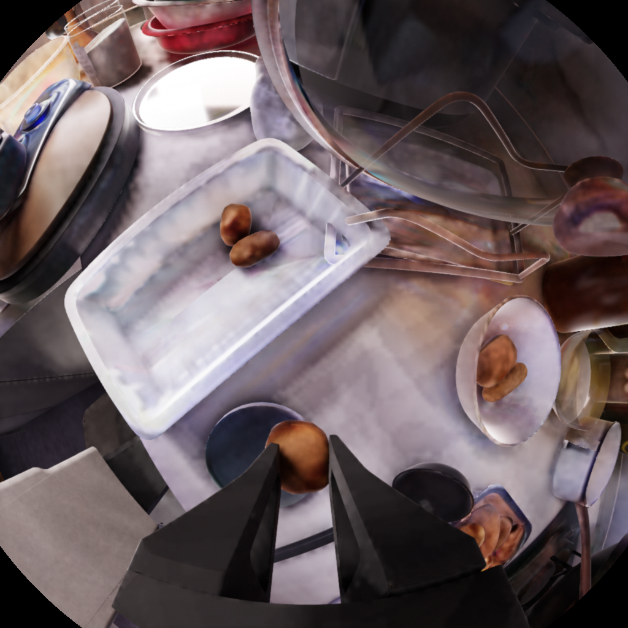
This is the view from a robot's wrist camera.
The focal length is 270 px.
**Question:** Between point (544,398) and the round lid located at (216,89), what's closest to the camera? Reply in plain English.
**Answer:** It's point (544,398).

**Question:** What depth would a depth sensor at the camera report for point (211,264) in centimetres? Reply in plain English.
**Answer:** The camera is 20.2 centimeters from point (211,264).

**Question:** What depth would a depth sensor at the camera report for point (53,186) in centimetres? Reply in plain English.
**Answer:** The depth is 14.3 centimeters.

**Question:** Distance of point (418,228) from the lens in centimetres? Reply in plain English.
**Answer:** 23.2 centimeters from the camera.

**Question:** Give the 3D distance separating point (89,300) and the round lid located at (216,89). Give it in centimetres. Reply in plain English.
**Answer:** Somewhere around 27.0 centimeters.

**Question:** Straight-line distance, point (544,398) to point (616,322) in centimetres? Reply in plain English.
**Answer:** I'd say 13.4 centimeters.

